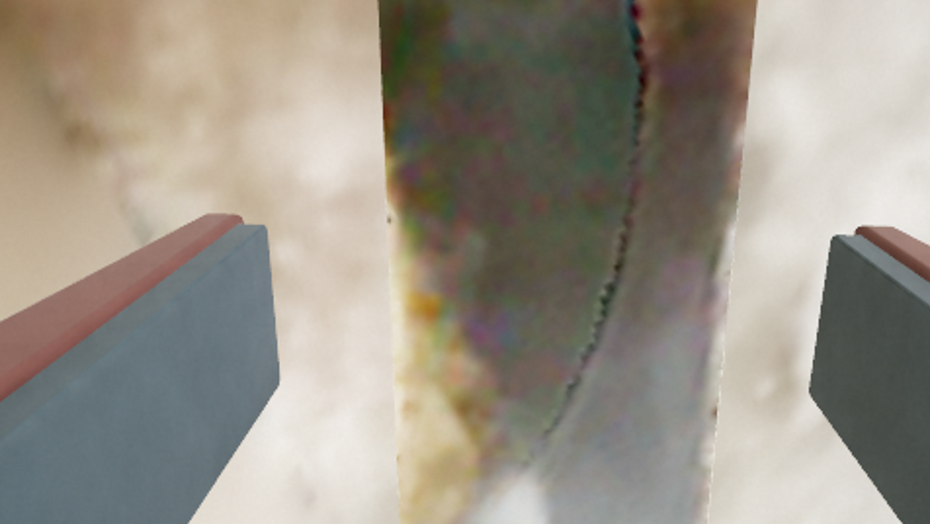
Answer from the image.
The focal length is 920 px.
(1) By how much, and which way, is the dark grey rectangular slab at (604, 249) off to the side of the gripper?
Solution: Right 0.3 inches
(2) By how much, and which way, is point (467, 321) off to the side of the gripper?
Solution: Left 0.4 inches
(3) Could you work out the full three-part move from my fingertips to point (553, 79)?
Solution: Right 0.0 inches; up 0.9 inches; forward 0.5 inches
(4) How far in front of the end effector tip, along its axis, is the dark grey rectangular slab at (604, 249)?
Solution: 0.5 inches
(5) Given the gripper's current pointing direction, how far ahead of the fingertips is point (467, 321)?
Solution: 0.5 inches
